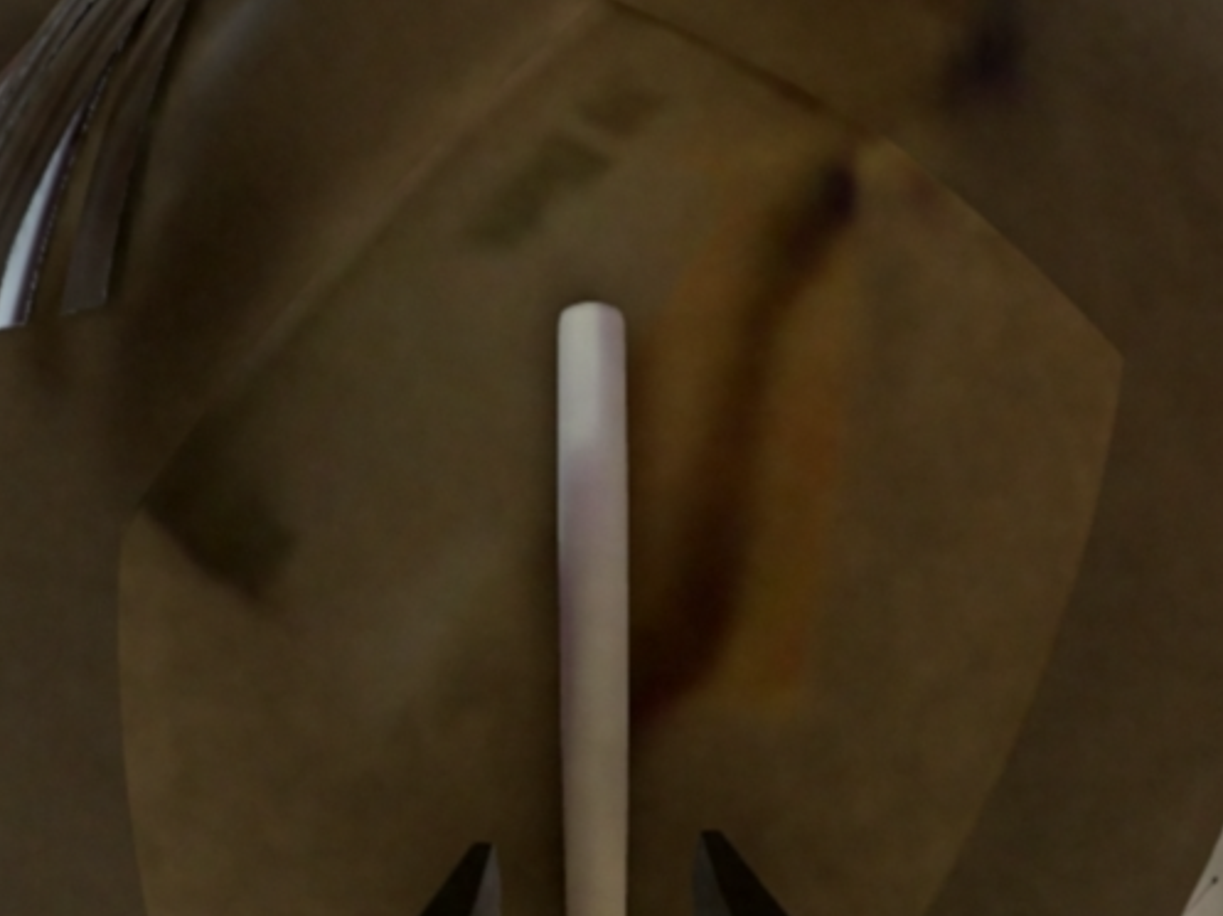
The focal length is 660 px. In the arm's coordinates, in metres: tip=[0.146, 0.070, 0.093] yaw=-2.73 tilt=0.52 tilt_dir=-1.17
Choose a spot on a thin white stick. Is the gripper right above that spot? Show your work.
Thin white stick: at (591, 739)
Going straight down, the gripper lands at: (595, 846)
Gap right in the image ≈ 0.000 m
Gap up in the image ≈ 0.020 m
Image right, in the arm's axes = (cos(yaw), sin(yaw)) = (cos(-2.73), sin(-2.73)) = (-0.916, -0.400)
Image up, in the arm's axes = (-sin(yaw), cos(yaw)) = (0.400, -0.916)
Move = gap right * image right + gap up * image up = 0.000 * (-0.916, -0.400) + 0.020 * (0.400, -0.916) = (0.008, -0.018) m
Goal = tip + move = (0.146, 0.070) + (0.008, -0.018) = (0.154, 0.052) m
Length of the move = sqrt(0.008^2 + (-0.018)^2) = 0.01970 m
Lined up (within 0.02 m)? 0.01970 < 0.02, so yes
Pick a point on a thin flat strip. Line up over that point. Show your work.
Thin flat strip: at (87, 289)
Going straight down, the gripper lands at: (595, 846)
Gap right in the image ≈ -0.121 m
Gap up in the image ≈ 0.105 m
Image right, in the arm's axes = (cos(yaw), sin(yaw)) = (cos(-2.73), sin(-2.73)) = (-0.916, -0.400)
Image up, in the arm's axes = (-sin(yaw), cos(yaw)) = (0.400, -0.916)
Move = gap right * image right + gap up * image up = -0.121 * (-0.916, -0.400) + 0.105 * (0.400, -0.916) = (0.153, -0.048) m
Goal = tip + move = (0.146, 0.070) + (0.153, -0.048) = (0.299, 0.022) m
Length of the move = sqrt(0.153^2 + (-0.048)^2) = 0.160 m
Already lined up (within 0.02 m)? 0.160 >= 0.02, so no
